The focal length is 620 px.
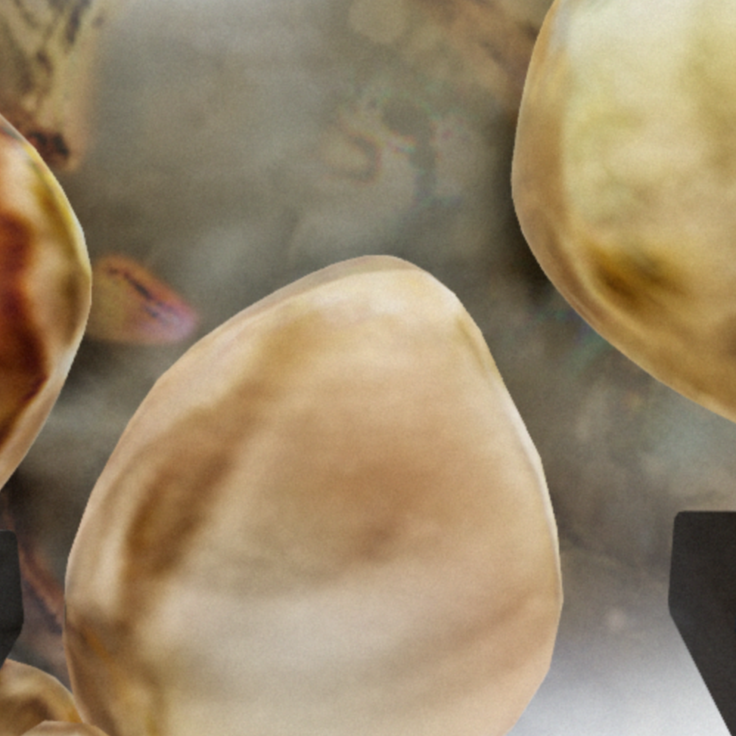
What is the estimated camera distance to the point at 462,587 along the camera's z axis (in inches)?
2.69

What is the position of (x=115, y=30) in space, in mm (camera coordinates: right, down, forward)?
(-54, -73, 134)

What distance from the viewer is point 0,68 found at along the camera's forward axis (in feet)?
0.440

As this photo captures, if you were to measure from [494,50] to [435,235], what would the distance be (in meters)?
0.042

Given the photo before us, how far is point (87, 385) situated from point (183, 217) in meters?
0.042

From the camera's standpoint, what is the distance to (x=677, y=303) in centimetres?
8.1

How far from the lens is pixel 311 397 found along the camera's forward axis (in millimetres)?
68

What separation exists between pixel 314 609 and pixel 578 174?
0.229 feet

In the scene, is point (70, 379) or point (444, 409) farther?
point (70, 379)

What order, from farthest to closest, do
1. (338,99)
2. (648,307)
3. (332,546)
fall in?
(338,99) → (648,307) → (332,546)

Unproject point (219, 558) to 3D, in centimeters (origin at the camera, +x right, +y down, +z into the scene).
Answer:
(-1.5, 1.9, 6.3)

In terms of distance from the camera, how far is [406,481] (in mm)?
67

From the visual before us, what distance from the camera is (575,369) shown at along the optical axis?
0.135m

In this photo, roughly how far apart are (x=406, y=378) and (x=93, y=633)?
4.5 cm

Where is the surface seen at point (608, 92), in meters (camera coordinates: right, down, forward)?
(0.033, -0.038, 0.086)

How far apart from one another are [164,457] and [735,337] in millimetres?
68

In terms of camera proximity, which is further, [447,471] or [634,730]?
[634,730]

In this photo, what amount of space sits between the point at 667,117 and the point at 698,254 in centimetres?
1.8

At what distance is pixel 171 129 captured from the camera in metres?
0.134

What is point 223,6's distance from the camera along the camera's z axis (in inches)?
5.28

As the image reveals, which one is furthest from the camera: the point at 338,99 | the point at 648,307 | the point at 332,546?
the point at 338,99

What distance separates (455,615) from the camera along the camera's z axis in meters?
0.068

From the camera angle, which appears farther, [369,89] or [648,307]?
[369,89]
